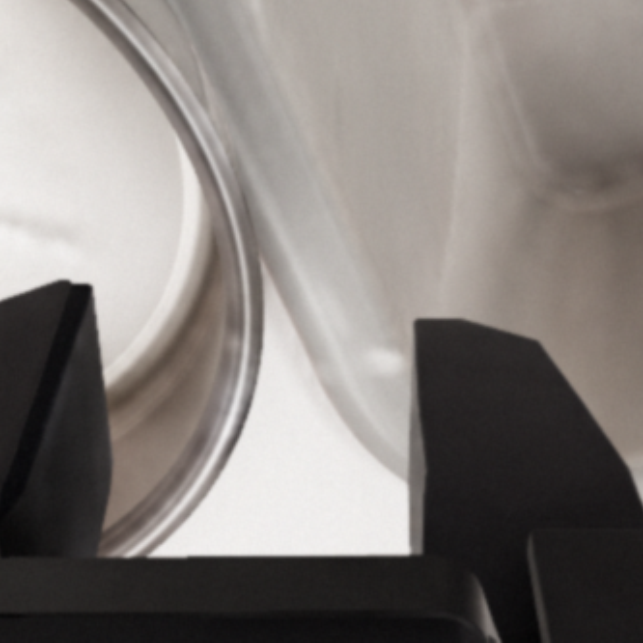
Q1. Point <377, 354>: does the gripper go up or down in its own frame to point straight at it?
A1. Down

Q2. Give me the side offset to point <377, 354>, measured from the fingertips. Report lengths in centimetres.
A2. Right 1.2cm

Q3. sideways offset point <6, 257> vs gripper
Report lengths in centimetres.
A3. Left 3.6cm

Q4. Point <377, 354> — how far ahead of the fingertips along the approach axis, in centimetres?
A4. Approx. 4.2cm

